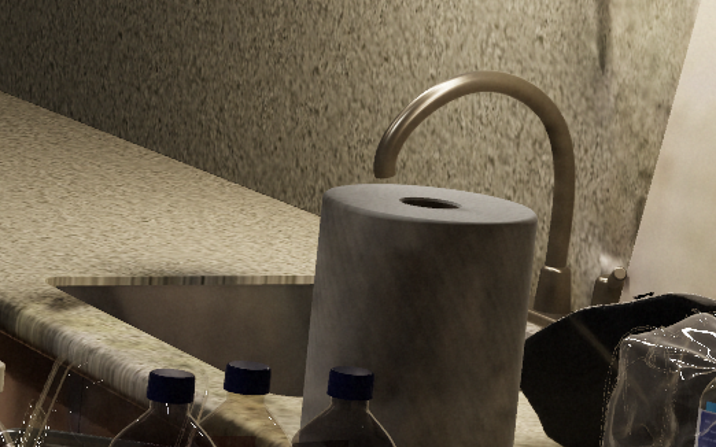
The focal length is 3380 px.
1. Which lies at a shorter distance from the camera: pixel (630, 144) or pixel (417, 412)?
pixel (417, 412)
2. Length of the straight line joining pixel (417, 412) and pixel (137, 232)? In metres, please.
1.45
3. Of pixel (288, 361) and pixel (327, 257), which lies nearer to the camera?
pixel (327, 257)
